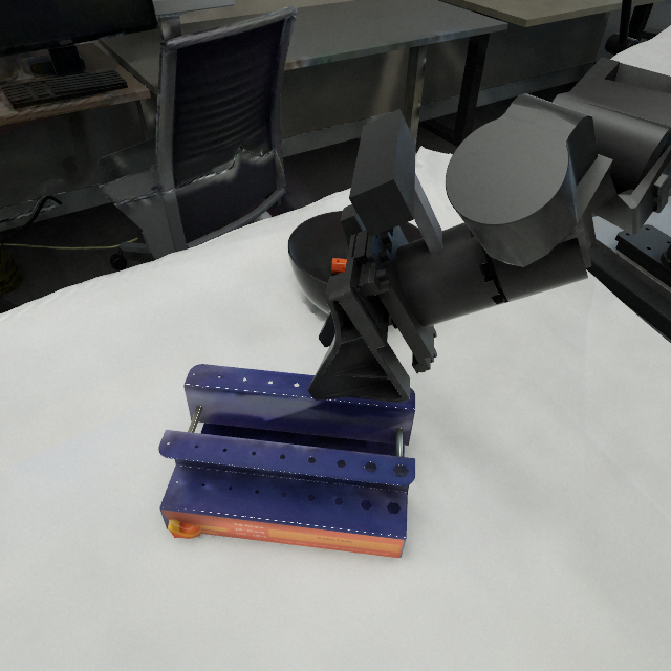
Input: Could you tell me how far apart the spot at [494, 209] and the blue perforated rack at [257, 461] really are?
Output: 9.5 inches
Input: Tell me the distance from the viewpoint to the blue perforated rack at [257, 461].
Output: 15.5 inches
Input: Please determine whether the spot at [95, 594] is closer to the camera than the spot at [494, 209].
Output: no
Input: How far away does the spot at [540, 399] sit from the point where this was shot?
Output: 21.6 inches
